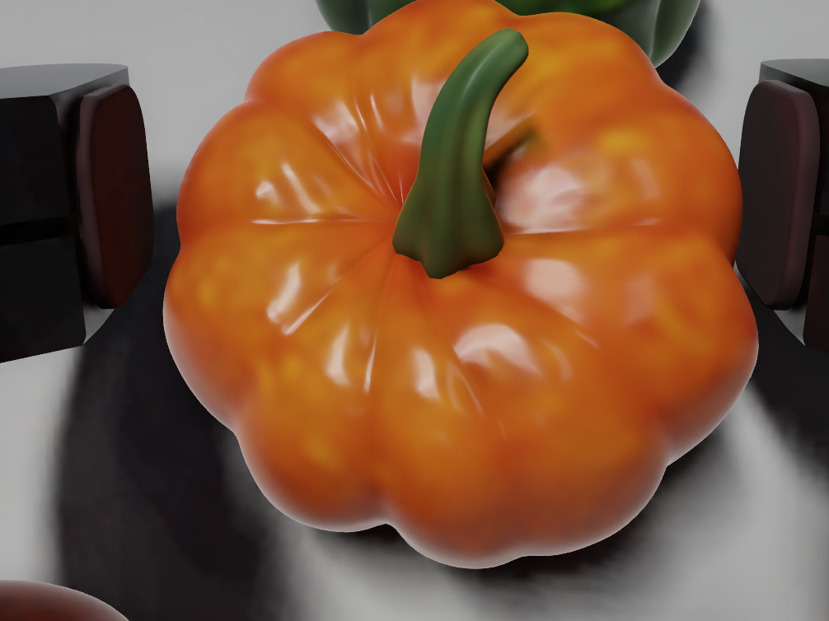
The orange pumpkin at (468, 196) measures 3.0 inches across.
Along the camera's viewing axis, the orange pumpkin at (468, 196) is 3.9 inches out.
